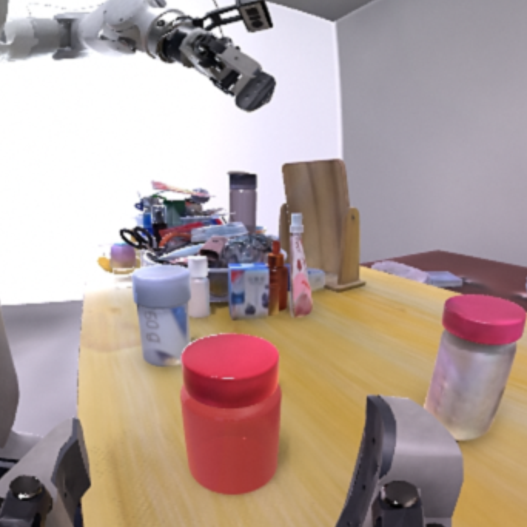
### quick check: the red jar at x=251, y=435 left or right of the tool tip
right

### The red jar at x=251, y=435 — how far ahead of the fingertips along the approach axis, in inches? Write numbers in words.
two inches

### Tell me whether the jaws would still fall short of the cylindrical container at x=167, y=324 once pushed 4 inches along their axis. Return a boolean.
true

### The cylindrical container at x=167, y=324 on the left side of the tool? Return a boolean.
true

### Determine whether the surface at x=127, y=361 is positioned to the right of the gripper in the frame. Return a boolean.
false

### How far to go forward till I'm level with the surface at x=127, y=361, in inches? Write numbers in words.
eight inches

